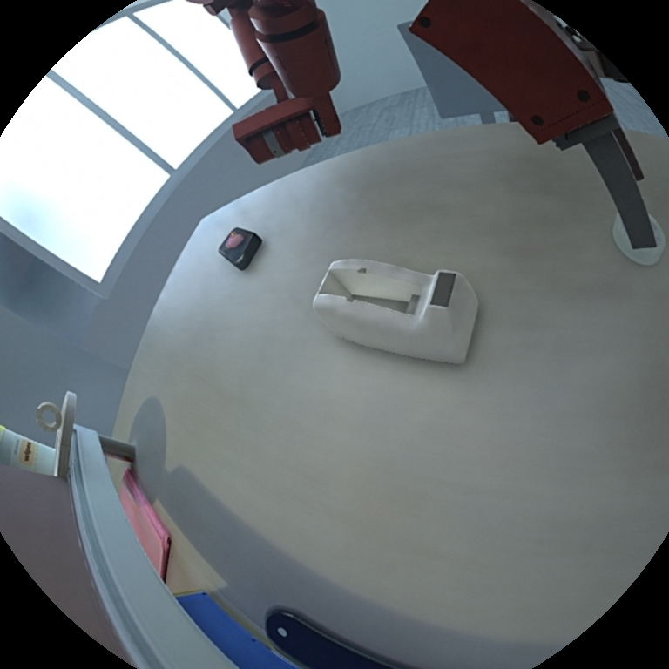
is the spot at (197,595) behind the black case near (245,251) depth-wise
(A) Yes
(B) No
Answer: B
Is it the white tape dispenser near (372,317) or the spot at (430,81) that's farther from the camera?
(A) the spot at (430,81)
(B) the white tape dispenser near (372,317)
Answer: A
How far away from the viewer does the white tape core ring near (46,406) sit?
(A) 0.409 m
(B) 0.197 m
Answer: B
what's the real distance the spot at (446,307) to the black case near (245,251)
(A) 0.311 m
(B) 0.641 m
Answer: A
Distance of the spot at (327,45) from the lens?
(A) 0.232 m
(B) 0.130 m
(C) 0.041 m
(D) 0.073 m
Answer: B
